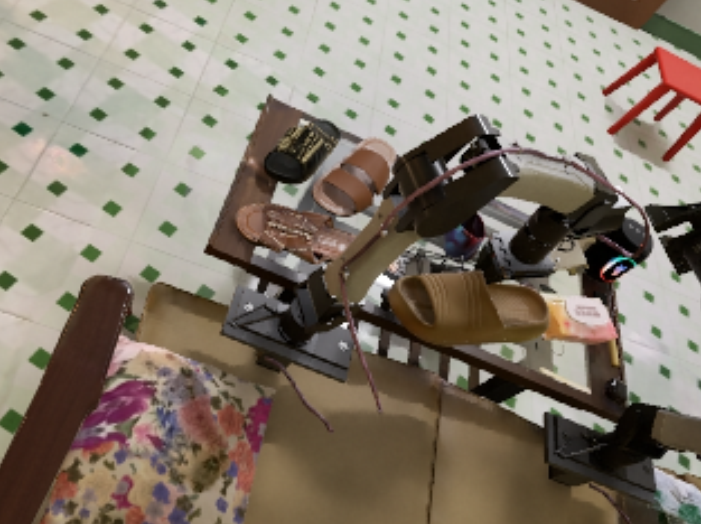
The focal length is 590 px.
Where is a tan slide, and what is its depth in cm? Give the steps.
Position in the image: (511, 310)
Edges: (466, 271), (470, 344)
Span in pixels = sqrt((470 - 466)^2 + (344 - 271)^2) = 73 px
Actual span: about 12.0 cm
Distance from the camera = focal length * actual span / span in pixels = 590 * 12.0 / 73 = 97.0 cm
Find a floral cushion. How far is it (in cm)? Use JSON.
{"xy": [117, 511], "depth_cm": 78.6}
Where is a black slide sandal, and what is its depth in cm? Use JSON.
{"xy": [294, 155], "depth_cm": 114.4}
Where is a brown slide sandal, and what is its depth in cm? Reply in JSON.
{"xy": [354, 169], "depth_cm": 124.6}
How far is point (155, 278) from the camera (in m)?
1.482
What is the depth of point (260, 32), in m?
2.135
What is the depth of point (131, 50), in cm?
187.0
